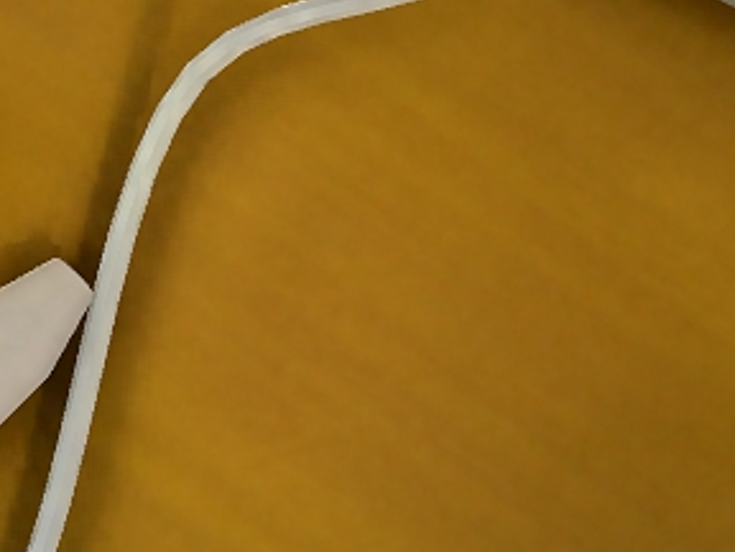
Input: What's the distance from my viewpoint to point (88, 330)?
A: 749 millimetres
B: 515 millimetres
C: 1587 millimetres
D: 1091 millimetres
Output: A
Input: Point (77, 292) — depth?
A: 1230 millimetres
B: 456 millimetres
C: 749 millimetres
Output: C
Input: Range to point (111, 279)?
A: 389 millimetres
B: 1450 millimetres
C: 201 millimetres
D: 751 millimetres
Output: D
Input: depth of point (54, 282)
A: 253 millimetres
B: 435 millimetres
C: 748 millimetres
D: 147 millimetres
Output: C
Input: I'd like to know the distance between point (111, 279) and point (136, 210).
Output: 14 millimetres
